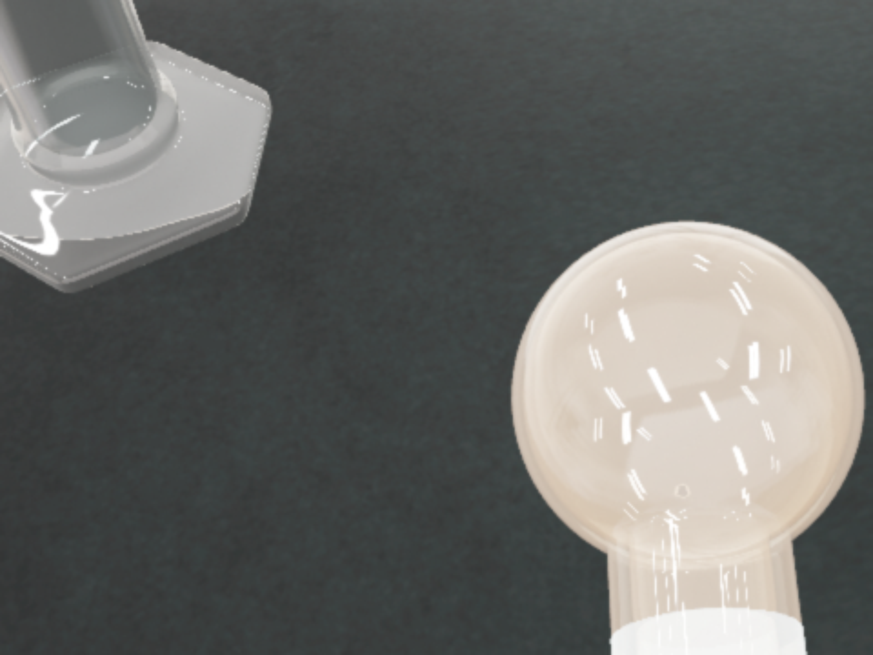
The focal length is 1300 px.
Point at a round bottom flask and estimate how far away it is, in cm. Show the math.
Pixel: (715, 408)
Edge pixels: (516, 438), (860, 438)
Size in the image = 860 - 516 = 344 px
Real size: about 4.5 cm
Distance = focal length * real size / size in the image = 1300 * 4.5 / 344 = 17.0 cm
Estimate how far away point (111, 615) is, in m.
0.190
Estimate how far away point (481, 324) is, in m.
0.223
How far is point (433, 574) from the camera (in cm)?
19.2
